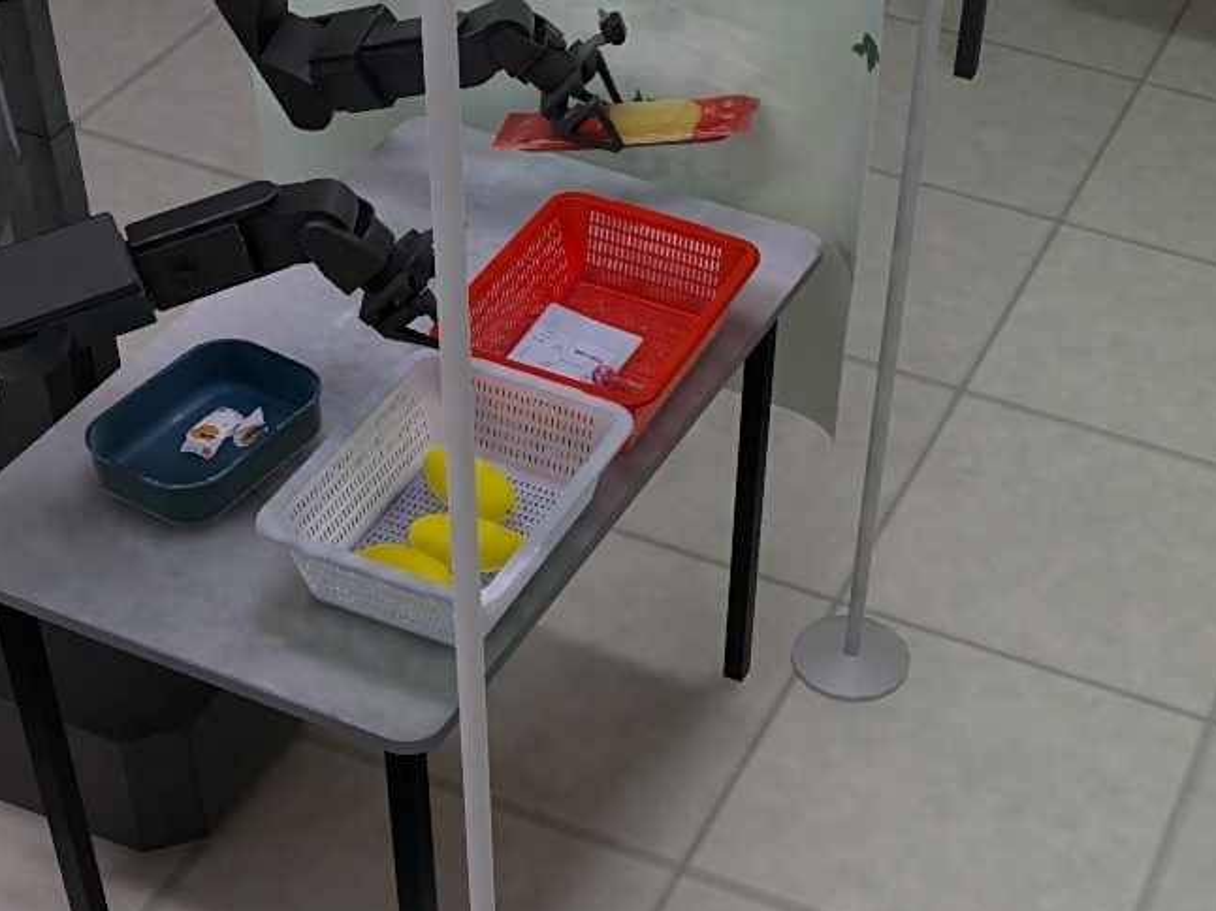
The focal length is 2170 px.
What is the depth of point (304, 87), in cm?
263.6
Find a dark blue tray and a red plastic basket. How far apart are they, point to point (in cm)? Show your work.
Dark blue tray: pixel (249, 375), depth ≈ 240.6 cm
Red plastic basket: pixel (691, 347), depth ≈ 236.3 cm
Offset in the image plane ≈ 49.4 cm
Depth offset = 240.6 − 236.3 = 4.3 cm
Straight-line distance = √(offset in the image plane² + depth offset²) = √(49.4² + 4.3²) = 49.6 cm
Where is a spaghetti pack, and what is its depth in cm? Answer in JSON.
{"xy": [676, 127], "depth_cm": 259.9}
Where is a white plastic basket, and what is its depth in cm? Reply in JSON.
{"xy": [341, 554], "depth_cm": 208.3}
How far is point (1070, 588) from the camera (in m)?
3.41
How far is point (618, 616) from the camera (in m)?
3.29
